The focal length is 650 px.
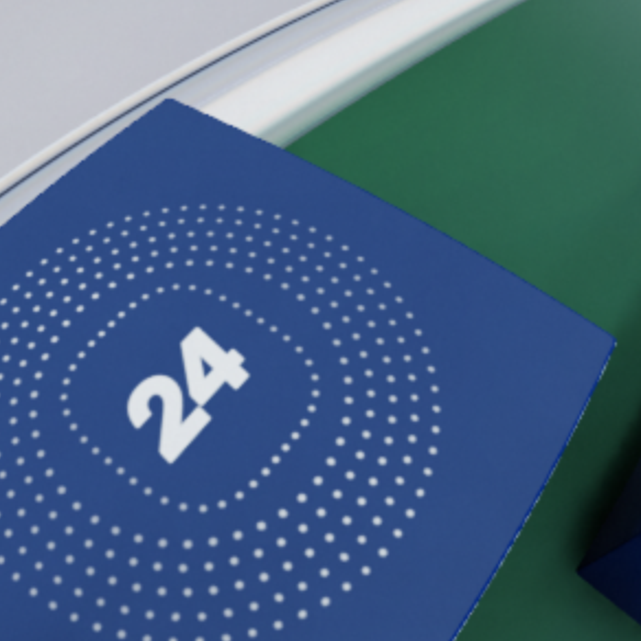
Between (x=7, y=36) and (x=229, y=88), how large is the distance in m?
0.15

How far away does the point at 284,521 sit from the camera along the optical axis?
0.10 m

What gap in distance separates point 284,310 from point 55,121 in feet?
0.67

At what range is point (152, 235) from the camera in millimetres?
135

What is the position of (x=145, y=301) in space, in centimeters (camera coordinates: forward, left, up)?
(12.5, 3.4, 0.4)

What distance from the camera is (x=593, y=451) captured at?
198mm

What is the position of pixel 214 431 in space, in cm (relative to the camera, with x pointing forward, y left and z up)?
(11.0, 1.8, -1.9)

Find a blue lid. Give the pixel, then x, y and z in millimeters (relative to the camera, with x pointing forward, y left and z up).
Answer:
(214, 455), at (108, 18, -23)

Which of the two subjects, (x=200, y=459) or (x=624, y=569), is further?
(x=624, y=569)

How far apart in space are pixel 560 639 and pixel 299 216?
0.448ft

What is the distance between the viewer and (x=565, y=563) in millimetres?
176

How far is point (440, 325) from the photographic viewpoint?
12.7 cm

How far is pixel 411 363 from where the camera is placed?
0.397ft

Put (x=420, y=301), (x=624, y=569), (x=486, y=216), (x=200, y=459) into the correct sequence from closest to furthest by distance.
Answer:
(x=200, y=459), (x=420, y=301), (x=624, y=569), (x=486, y=216)

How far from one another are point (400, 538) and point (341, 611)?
0.051ft

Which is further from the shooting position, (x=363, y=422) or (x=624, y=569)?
(x=624, y=569)

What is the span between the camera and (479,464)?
0.11 metres

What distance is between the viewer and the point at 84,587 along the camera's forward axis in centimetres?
9.3
